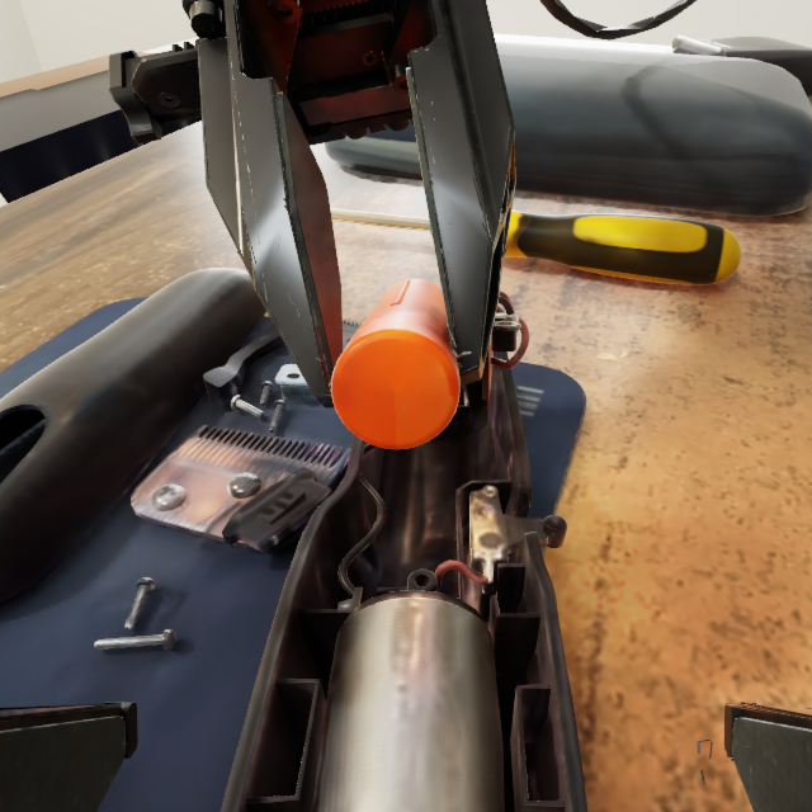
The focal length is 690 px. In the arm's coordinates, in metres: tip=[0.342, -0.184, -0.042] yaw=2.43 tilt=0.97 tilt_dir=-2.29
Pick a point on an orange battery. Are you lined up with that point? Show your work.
Orange battery: at (372, 396)
Spot straight below the gripper: (433, 796)
Gap right in the image ≈ -0.010 m
Gap up in the image ≈ 0.041 m
Image right, in the arm's axes = (cos(yaw), sin(yaw)) = (cos(2.43), sin(2.43)) = (-0.757, 0.653)
Image up, in the arm's axes = (-sin(yaw), cos(yaw)) = (-0.653, -0.757)
Move = gap right × image right + gap up × image up = -0.010 × (-0.757, 0.653) + 0.041 × (-0.653, -0.757) = (-0.019, -0.038) m
Goal = tip + move = (0.342, -0.184) + (-0.019, -0.038) = (0.323, -0.222) m
Length of the move = √((-0.019)² + (-0.038)²) = 0.042 m
Lined up (within 0.02 m)? 0.042 ≥ 0.02, so no
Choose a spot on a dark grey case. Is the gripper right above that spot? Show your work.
Dark grey case: at (593, 113)
Spot straight below the gripper: (433, 796)
Gap right in the image ≈ 0.062 m
Gap up in the image ≈ 0.314 m
Image right, in the arm's axes = (cos(yaw), sin(yaw)) = (cos(2.43), sin(2.43)) = (-0.757, 0.653)
Image up, in the arm's axes = (-sin(yaw), cos(yaw)) = (-0.653, -0.757)
Move = gap right × image right + gap up × image up = 0.062 × (-0.757, 0.653) + 0.314 × (-0.653, -0.757) = (-0.252, -0.197) m
Goal = tip + move = (0.342, -0.184) + (-0.252, -0.197) = (0.090, -0.381) m
Length of the move = √((-0.252)² + (-0.197)²) = 0.320 m
Lined up (within 0.02 m)? 0.320 ≥ 0.02, so no
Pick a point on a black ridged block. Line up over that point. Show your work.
Black ridged block: at (263, 517)
Spot straight below the gripper: (433, 796)
Gap right in the image ≈ -0.043 m
Gap up in the image ≈ 0.070 m
Image right, in the arm's axes = (cos(yaw), sin(yaw)) = (cos(2.43), sin(2.43)) = (-0.757, 0.653)
Image up, in the arm's axes = (-sin(yaw), cos(yaw)) = (-0.653, -0.757)
Move = gap right × image right + gap up × image up = -0.043 × (-0.757, 0.653) + 0.070 × (-0.653, -0.757) = (-0.013, -0.081) m
Goal = tip + move = (0.342, -0.184) + (-0.013, -0.081) = (0.329, -0.265) m
Length of the move = √((-0.013)² + (-0.081)²) = 0.082 m
Lined up before moving (within 0.02 m)? 0.082 ≥ 0.02, so no
